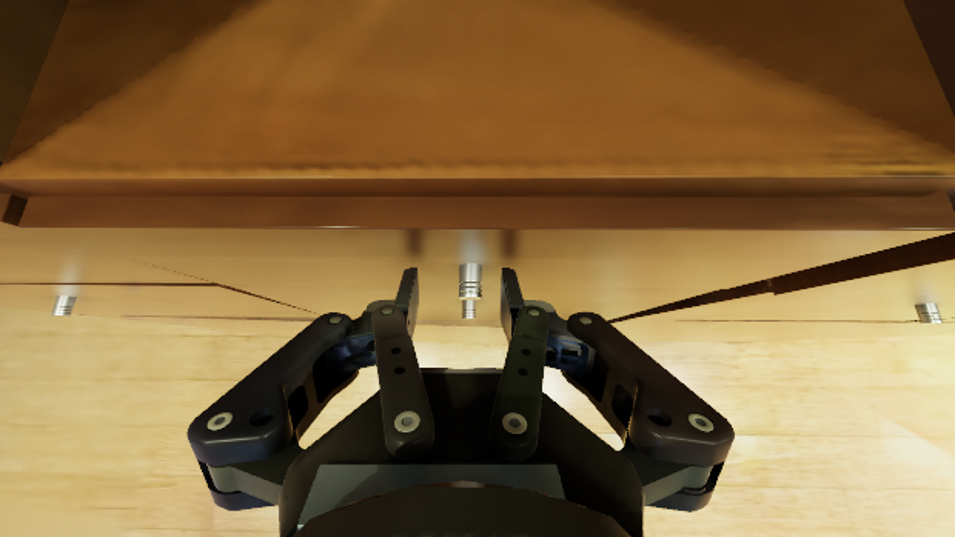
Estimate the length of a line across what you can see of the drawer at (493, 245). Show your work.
True span: about 34.8 cm
Edges: (98, 249), (913, 242)
Span in the image = sqrt((913 - 98)^2 + (249 - 242)^2) = 815 px
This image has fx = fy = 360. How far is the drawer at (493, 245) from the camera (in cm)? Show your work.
Depth = focal length * true span / span in the image = 360 * 34.8 / 815 = 15.4 cm
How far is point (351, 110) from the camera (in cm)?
12.9
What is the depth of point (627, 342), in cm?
12.0
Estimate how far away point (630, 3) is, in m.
0.140
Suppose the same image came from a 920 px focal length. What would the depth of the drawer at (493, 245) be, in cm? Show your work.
Depth = focal length * true span / span in the image = 920 * 34.8 / 815 = 39.3 cm
